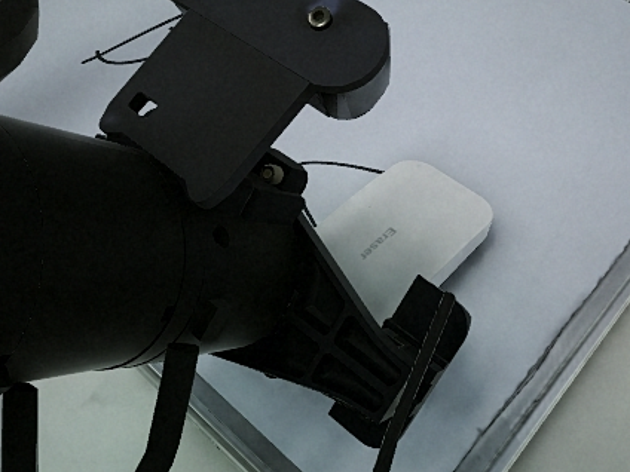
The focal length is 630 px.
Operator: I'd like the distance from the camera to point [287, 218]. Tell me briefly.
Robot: Close to 0.190 m.
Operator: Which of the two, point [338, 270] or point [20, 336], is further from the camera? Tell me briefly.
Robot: Point [338, 270] is farther.
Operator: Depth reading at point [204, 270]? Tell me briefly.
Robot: It's about 0.154 m away.
